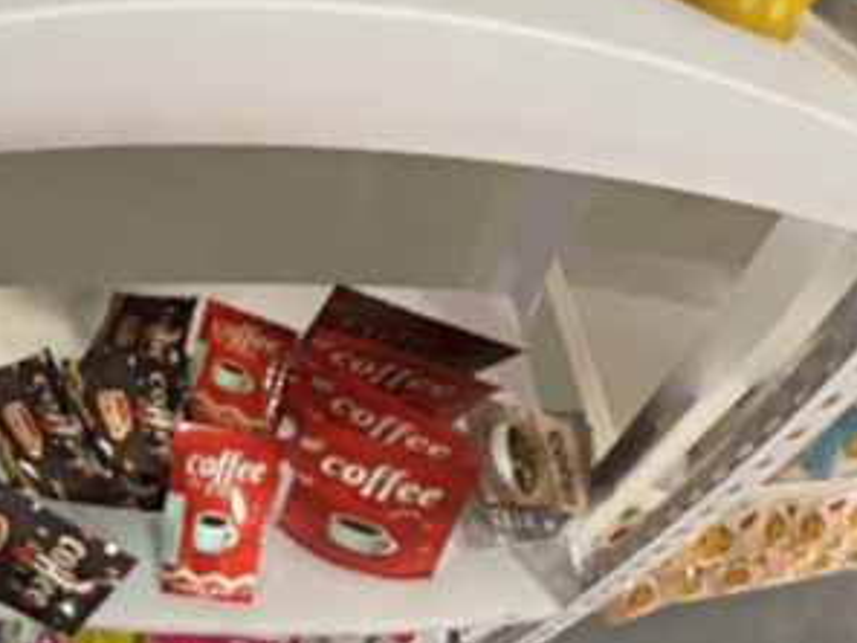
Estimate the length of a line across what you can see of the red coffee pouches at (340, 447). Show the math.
Real size ≈ 29.7 cm
Opposite edges: (174, 433), (590, 470)
Size in pixels = √((590 − 174)² + (470 − 433)²) = 418 px
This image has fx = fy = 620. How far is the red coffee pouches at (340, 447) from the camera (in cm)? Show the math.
Distance from the camera = focal length × real size ÷ size in pixels = 620 × 29.7 ÷ 418 = 44.1 cm
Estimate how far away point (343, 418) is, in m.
0.454
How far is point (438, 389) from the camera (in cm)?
42.6
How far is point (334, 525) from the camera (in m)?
0.440
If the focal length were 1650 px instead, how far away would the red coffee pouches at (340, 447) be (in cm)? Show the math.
Distance from the camera = focal length × real size ÷ size in pixels = 1650 × 29.7 ÷ 418 = 117.2 cm
